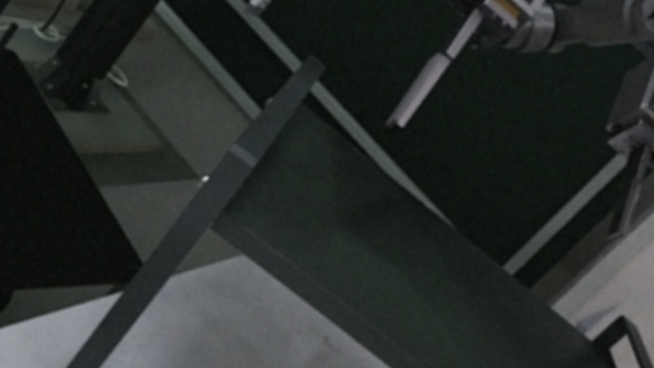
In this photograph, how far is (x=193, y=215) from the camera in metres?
0.395

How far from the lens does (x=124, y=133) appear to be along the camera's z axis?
6.710 feet

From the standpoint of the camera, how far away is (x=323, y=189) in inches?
19.40

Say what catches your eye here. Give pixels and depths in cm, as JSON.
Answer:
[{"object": "small black metal shelf", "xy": [275, 184], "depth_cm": 45.3}]

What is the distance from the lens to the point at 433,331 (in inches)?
17.61

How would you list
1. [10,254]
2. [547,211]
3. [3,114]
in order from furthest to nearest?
[547,211]
[3,114]
[10,254]

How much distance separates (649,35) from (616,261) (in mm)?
1273

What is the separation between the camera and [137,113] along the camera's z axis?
2.215 meters

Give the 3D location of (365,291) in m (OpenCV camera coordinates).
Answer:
(0.021, 0.057, 0.429)

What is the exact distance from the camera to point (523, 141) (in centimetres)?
228.7

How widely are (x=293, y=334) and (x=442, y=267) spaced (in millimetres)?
168

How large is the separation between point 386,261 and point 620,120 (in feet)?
0.974

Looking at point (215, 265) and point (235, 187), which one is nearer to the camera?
point (235, 187)

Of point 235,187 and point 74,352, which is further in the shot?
point 74,352

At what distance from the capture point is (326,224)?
459 millimetres

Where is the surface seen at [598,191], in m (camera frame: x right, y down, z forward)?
(0.750, 0.020, 2.168)

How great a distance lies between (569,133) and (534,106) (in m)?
0.125

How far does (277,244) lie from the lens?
1.326 feet
